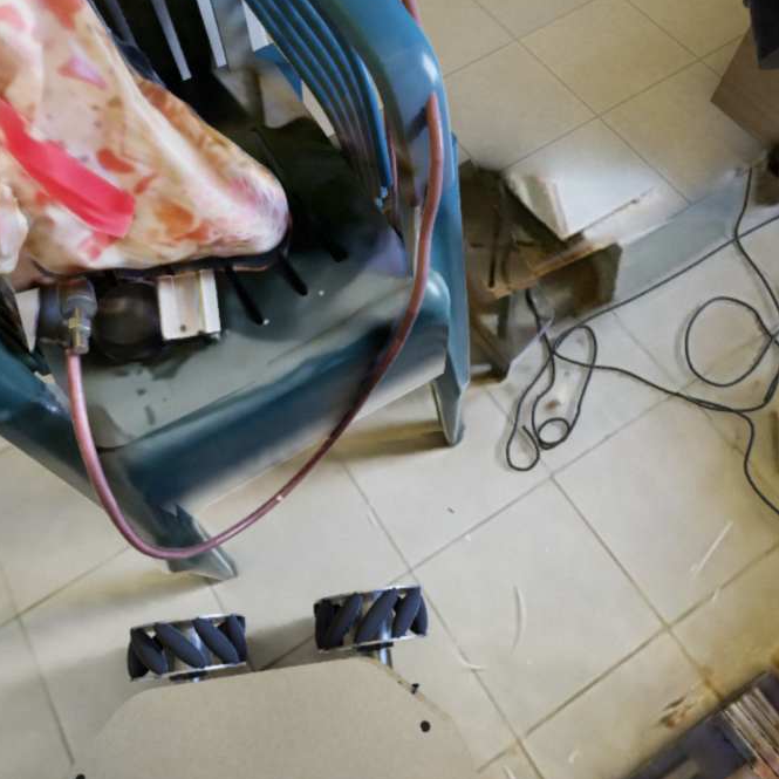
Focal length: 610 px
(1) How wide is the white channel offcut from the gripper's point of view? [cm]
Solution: That'd be about 6.3 cm.
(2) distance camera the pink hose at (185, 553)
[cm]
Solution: Somewhere near 74.0 cm.
